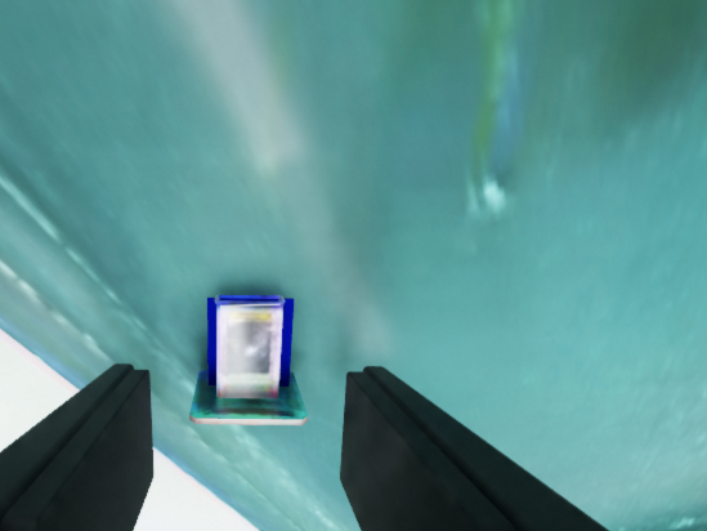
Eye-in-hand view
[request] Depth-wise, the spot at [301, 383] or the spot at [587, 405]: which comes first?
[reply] the spot at [301, 383]
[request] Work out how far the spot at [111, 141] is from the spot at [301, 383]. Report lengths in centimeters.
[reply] approximately 6.7 centimetres
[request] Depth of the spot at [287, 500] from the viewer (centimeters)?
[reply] approximately 11.7 centimetres
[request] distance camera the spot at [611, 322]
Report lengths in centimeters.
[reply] approximately 10.3 centimetres
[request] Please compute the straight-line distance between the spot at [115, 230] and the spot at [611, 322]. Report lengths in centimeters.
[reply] approximately 10.4 centimetres
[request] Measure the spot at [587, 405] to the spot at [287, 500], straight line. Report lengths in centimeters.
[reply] approximately 8.8 centimetres
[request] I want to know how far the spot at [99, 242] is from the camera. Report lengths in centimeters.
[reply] approximately 6.0 centimetres
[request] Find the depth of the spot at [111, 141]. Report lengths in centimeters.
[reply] approximately 5.4 centimetres
